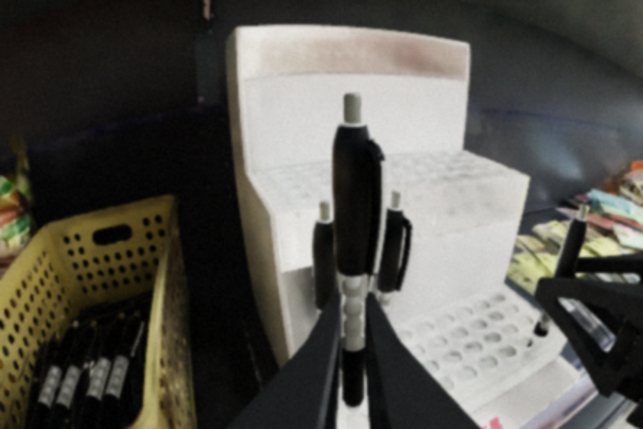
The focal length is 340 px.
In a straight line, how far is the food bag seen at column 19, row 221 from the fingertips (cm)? Roughly 36.6 cm
